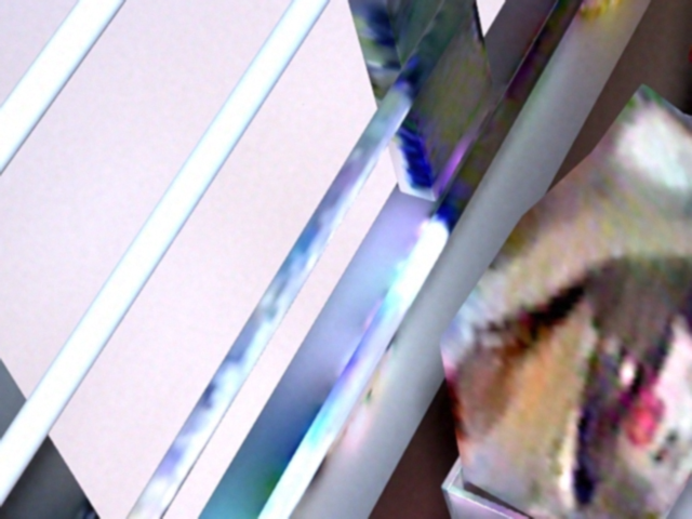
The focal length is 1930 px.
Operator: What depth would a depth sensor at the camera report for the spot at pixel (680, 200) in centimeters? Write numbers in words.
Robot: Ninety-seven centimetres
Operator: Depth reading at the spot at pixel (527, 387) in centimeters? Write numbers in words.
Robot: Ninety-two centimetres
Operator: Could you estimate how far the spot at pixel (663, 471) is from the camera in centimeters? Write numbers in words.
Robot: Ninety centimetres
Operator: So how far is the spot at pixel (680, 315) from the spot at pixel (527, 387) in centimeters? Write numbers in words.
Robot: Nine centimetres
